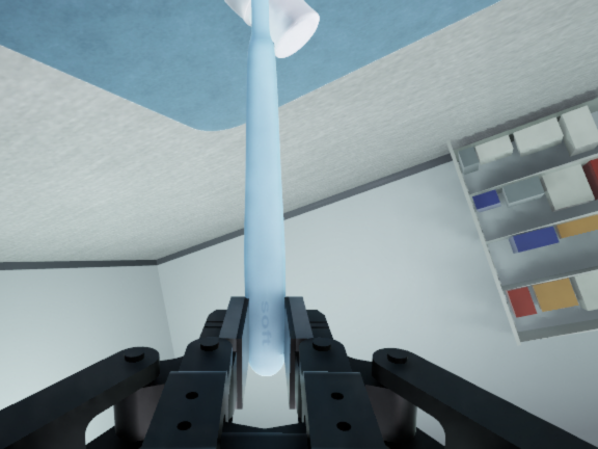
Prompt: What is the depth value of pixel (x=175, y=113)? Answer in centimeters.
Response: approx. 63.5 centimeters

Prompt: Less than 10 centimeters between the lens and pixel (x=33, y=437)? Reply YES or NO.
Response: YES

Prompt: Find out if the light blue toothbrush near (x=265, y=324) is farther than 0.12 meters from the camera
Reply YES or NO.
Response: YES

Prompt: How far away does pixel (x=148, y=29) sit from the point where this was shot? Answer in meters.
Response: approx. 0.448 meters

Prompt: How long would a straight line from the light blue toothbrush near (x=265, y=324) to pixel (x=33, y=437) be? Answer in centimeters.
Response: approx. 8.4 centimeters

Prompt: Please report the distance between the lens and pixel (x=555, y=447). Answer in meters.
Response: approx. 0.080 meters

